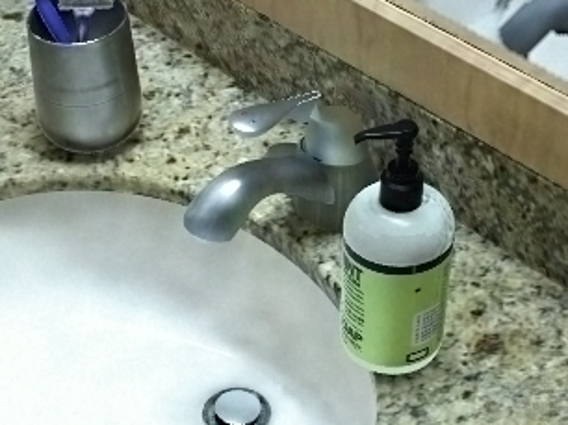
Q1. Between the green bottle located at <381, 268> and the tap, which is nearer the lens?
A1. The green bottle.

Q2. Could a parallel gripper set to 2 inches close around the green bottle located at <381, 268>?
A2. No.

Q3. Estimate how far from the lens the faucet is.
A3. 36.0 inches.

